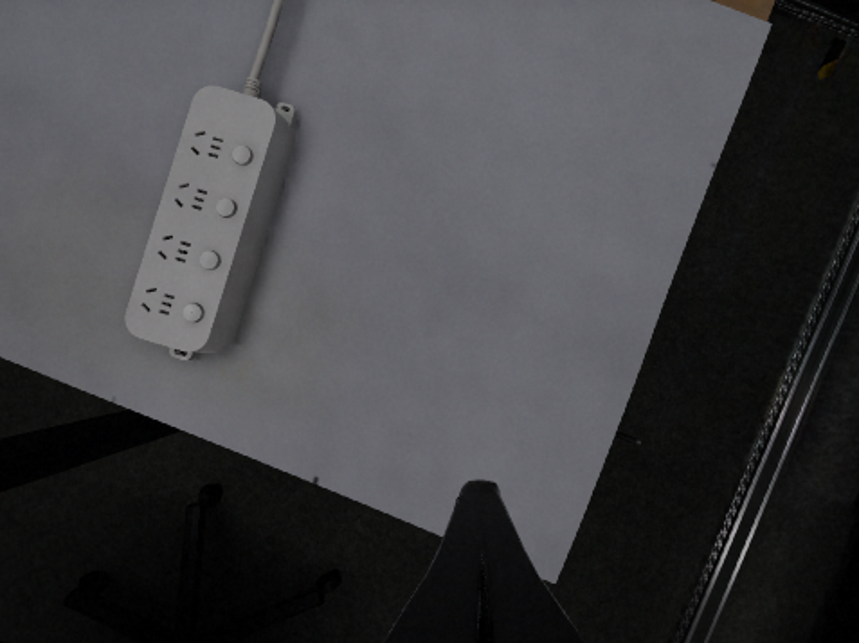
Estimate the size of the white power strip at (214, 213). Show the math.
Physical size ≈ 22.5 cm
Edges: (170, 354), (257, 79)
Size in pixels = √((257 - 170)² + (354 - 79)²) = 288 px
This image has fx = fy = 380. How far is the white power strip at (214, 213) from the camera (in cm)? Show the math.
Depth = focal length × physical size / size in pixels = 380 × 22.5 / 288 = 29.7 cm
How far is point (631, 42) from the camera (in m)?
0.325
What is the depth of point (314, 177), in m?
0.325
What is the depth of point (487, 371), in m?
0.321
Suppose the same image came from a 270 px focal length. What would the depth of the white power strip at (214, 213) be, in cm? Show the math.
Depth = focal length × physical size / size in pixels = 270 × 22.5 / 288 = 21.1 cm
